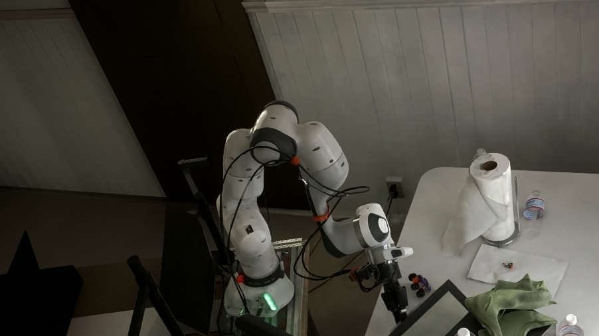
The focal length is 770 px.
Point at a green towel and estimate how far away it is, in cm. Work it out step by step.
Pixel: (509, 295)
Endpoints: (478, 333), (549, 291)
Size in the image = √((549 - 478)² + (333 - 291)²) = 82 px
Physical size ≈ 21.3 cm
Distance from the camera = focal length · physical size / size in the image = 770 · 21.3 / 82 = 200.0 cm
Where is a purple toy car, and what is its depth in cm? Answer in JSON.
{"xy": [416, 280], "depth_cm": 236.1}
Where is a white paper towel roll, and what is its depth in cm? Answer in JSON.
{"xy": [485, 203], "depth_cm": 235.1}
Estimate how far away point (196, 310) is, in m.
2.37
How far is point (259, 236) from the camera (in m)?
2.12
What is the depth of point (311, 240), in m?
3.76
